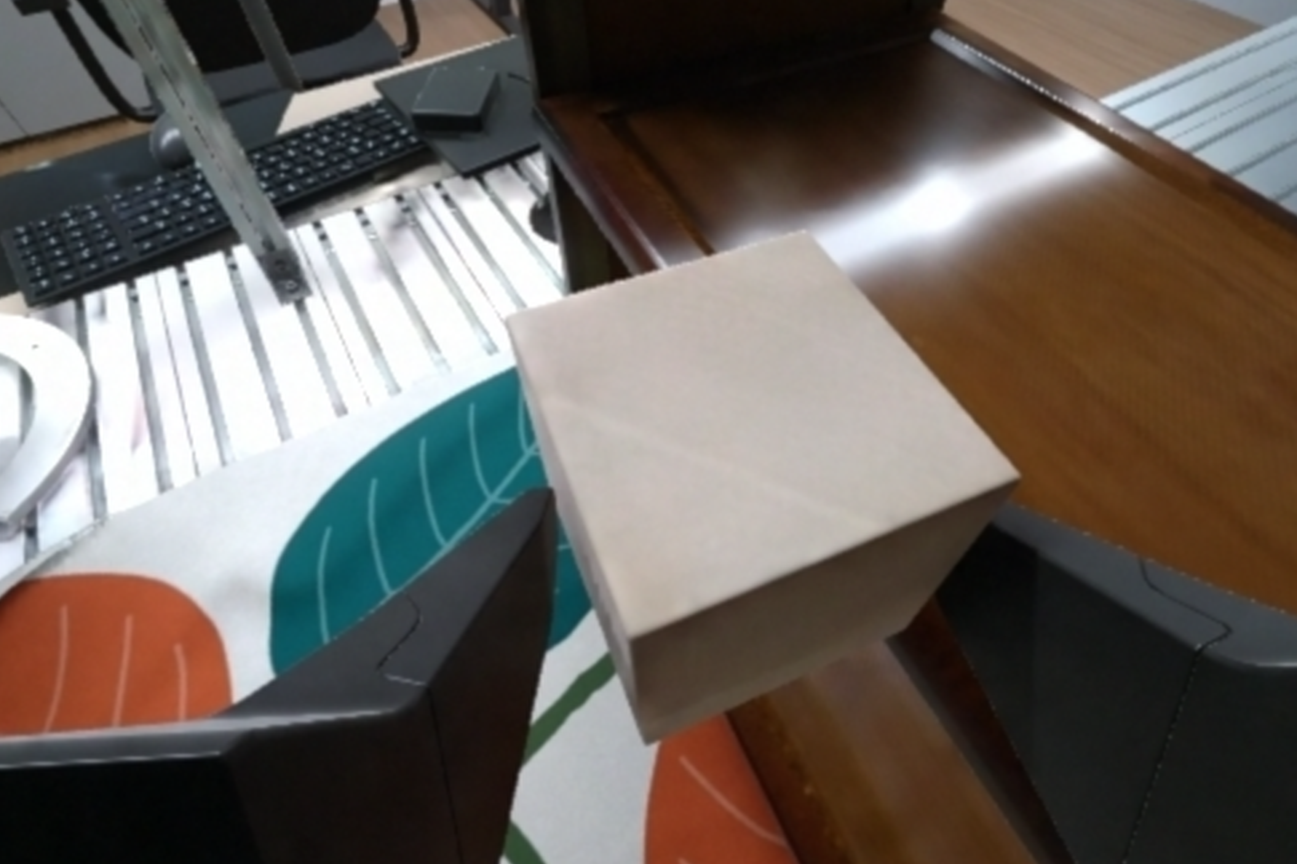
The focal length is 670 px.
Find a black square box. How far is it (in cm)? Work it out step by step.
Pixel: (445, 89)
Edges: (417, 98), (494, 102)
Size in pixels = sqrt((494 - 417)**2 + (102 - 98)**2) = 77 px
Real size ~ 8.0 cm
Distance = focal length * real size / size in pixels = 670 * 8.0 / 77 = 69.6 cm
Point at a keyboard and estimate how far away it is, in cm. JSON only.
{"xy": [76, 258], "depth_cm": 60.3}
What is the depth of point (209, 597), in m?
0.404
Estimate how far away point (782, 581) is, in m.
0.070
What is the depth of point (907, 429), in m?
0.081
